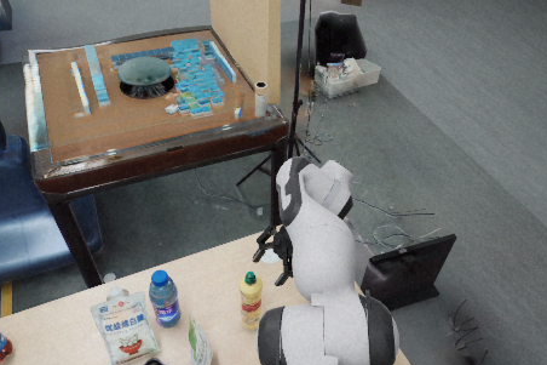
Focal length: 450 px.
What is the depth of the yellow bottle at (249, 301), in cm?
117.4
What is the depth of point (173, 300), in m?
1.157
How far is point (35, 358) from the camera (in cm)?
115.8
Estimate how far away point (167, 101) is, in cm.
193.0
